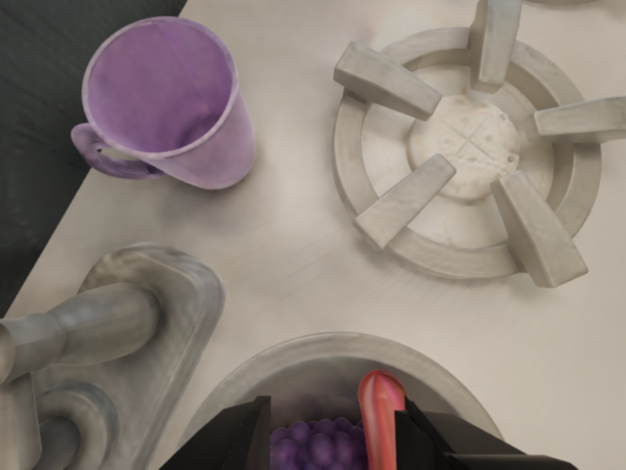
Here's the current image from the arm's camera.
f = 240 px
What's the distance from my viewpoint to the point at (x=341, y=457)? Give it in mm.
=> 130 mm
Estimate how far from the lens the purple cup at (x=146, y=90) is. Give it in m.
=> 0.099 m
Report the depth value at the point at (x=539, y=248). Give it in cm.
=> 9.5 cm
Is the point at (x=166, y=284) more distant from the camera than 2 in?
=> yep
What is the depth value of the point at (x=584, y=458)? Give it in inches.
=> 4.2 in
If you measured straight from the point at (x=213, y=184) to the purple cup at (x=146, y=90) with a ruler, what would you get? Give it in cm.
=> 4.5 cm
